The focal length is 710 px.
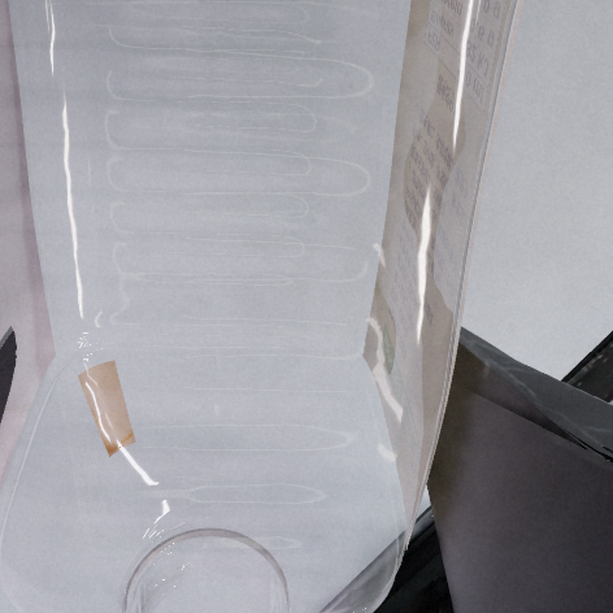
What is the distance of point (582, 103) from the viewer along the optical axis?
0.314 meters

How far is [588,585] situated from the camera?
8.1 centimetres

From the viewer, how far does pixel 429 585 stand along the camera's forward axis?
48.9 cm

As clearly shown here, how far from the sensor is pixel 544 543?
9.1 centimetres

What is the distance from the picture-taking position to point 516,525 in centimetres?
9.9

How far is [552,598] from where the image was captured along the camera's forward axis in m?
0.090
